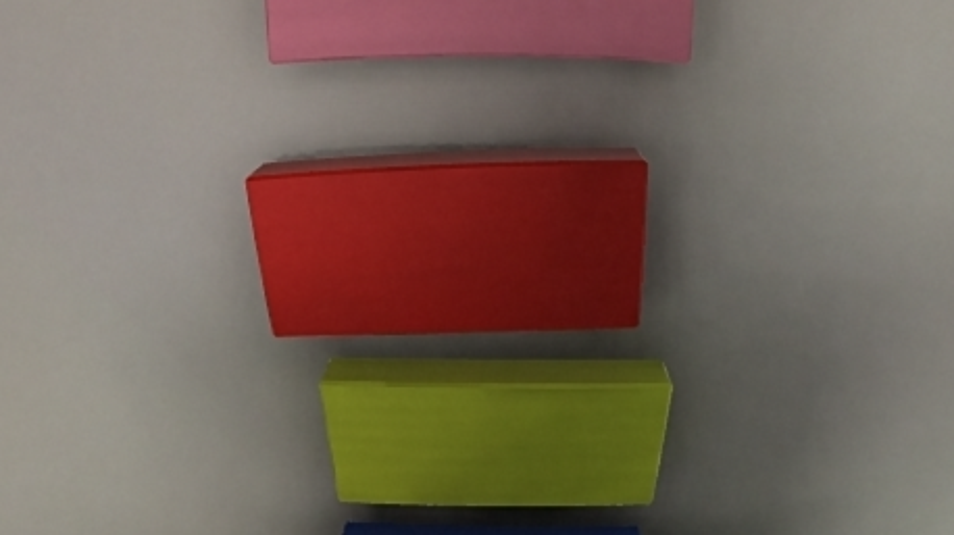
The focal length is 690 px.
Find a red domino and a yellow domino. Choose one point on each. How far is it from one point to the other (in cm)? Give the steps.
Red domino: pixel (394, 261), depth ~ 7.7 cm
Yellow domino: pixel (605, 450), depth ~ 8.9 cm
Offset across the image ~ 3.5 cm
Depth offset = 8.9 - 7.7 = 1.2 cm
Total distance = sqrt(offset across the image**2 + depth offset**2) = sqrt(3.5**2 + 1.2**2) = 3.7 cm
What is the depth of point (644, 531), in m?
0.106
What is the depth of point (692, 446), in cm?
9.8
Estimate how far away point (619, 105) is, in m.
0.076
